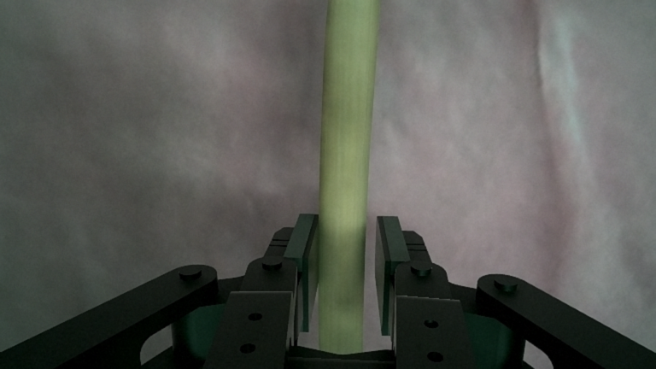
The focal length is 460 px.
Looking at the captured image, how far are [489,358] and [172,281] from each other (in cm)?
7.3

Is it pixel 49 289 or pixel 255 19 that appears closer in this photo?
pixel 255 19

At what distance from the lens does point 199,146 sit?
0.638ft

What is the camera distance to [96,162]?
7.88 inches

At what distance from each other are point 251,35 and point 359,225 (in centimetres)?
9.0

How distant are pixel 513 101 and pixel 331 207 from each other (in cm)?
9.0

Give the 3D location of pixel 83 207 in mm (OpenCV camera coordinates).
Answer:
(-110, 11, 207)

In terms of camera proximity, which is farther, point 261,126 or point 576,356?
point 261,126

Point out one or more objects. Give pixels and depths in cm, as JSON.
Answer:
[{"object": "wooden stick", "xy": [338, 191], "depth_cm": 13.8}]

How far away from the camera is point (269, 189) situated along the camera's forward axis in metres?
0.197

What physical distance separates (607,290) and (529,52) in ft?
0.358

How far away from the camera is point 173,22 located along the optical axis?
18.1 centimetres

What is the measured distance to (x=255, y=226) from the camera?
20.3cm

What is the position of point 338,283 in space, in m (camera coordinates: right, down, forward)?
(0.003, 0.032, 0.147)

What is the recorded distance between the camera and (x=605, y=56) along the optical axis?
0.566ft

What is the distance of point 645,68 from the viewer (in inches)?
6.80

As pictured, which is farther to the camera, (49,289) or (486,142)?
(49,289)

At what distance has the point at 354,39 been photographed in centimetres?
12.6
